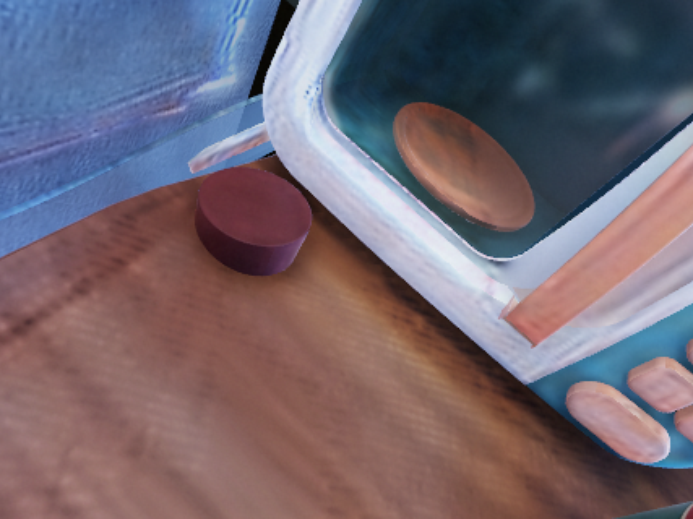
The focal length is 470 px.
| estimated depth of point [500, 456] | 18 cm |
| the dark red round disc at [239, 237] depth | 16 cm |
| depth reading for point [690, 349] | 15 cm |
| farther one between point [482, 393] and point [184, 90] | point [184, 90] |
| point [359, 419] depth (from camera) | 16 cm |
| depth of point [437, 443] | 17 cm |
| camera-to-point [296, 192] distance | 18 cm |
